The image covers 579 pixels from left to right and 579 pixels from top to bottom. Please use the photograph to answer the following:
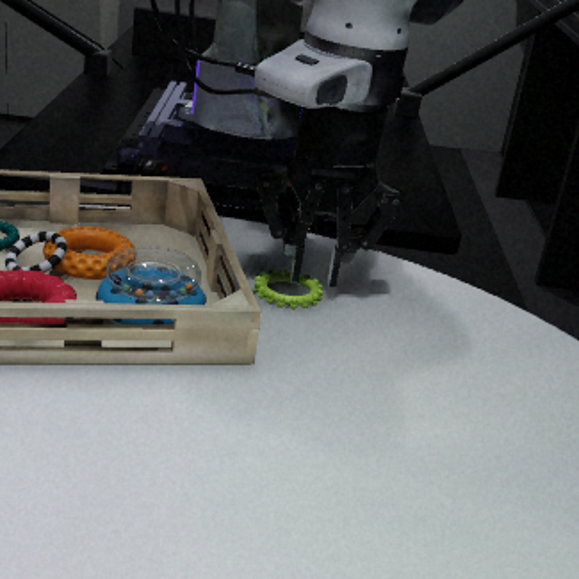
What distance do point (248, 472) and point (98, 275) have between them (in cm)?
30.5

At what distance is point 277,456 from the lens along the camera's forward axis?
70.6 centimetres

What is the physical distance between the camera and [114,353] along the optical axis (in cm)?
77.9

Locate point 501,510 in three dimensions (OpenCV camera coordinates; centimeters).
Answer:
(15.1, 15.7, 68.7)

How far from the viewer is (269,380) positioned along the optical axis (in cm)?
80.2

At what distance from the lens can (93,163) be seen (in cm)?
128.0

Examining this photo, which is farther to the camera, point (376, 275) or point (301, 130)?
point (376, 275)

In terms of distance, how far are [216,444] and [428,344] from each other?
27.2cm

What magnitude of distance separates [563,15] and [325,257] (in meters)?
0.793

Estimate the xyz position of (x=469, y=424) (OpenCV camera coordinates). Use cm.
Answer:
(14.5, 11.0, 78.5)

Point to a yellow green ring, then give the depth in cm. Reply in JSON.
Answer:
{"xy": [262, 280], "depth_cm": 94.7}

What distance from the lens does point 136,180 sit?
102.5 cm

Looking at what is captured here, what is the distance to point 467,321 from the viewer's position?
0.956 meters

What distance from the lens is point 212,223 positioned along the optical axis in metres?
0.947

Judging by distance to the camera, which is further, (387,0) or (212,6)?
(212,6)

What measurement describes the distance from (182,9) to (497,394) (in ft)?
4.281

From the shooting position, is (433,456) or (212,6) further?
(212,6)

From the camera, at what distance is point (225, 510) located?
0.641 metres
